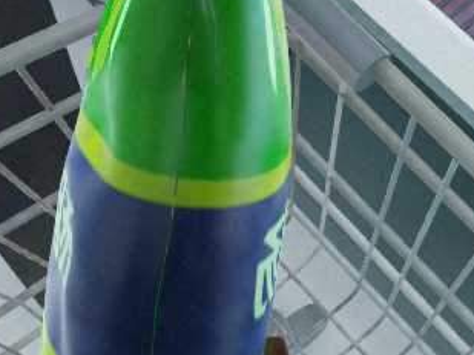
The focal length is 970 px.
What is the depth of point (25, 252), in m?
0.467
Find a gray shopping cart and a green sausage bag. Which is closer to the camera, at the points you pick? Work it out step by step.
Gray shopping cart: at (330, 29), depth ≈ 35.0 cm
Green sausage bag: at (187, 129), depth ≈ 13.4 cm
Comparison: 13.4 < 35.0
Answer: green sausage bag
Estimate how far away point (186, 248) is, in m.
0.142
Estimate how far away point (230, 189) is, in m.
0.141
